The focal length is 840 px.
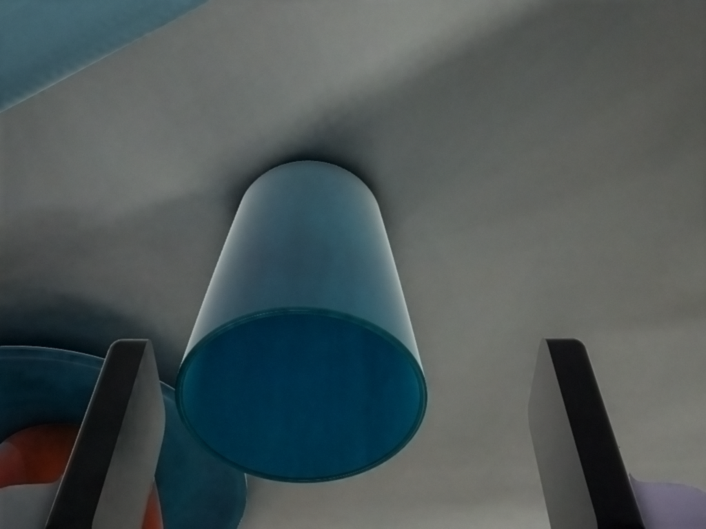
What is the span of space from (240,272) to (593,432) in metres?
0.061

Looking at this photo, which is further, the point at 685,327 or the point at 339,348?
the point at 685,327

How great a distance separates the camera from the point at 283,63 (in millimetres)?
159

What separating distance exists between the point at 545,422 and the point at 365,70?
0.073 metres

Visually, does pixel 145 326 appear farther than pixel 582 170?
Yes

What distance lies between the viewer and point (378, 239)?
155 mm

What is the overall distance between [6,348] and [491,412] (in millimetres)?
119

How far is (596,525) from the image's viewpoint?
0.350ft

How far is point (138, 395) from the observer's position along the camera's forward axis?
12.9cm

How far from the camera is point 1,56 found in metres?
0.054

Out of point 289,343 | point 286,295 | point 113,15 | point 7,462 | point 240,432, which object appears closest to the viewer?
point 113,15

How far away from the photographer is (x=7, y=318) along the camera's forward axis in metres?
0.196

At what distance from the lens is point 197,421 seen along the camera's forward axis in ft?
0.471

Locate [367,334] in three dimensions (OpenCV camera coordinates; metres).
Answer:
(0.003, 0.014, 0.168)

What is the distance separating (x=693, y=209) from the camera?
0.180 m

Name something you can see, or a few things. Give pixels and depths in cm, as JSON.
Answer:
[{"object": "blue cup", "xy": [266, 337], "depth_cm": 17.1}]

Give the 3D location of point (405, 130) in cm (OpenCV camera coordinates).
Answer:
(1.0, -2.7, 16.8)

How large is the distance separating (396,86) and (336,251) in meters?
0.040
